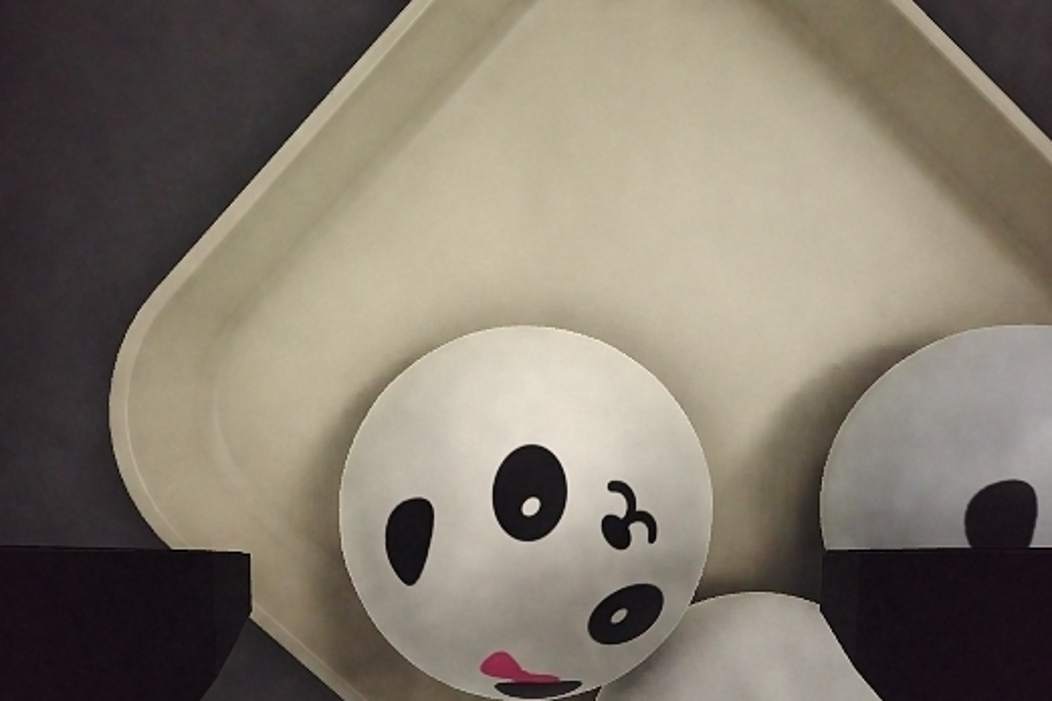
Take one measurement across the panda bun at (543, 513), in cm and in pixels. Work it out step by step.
Real size ~ 6.3 cm
Edge pixels: (339, 513), (712, 513)
Apparent size = 712 - 339 = 373 px
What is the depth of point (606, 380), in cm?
12.2
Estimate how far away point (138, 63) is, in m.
0.151
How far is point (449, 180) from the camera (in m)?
0.150
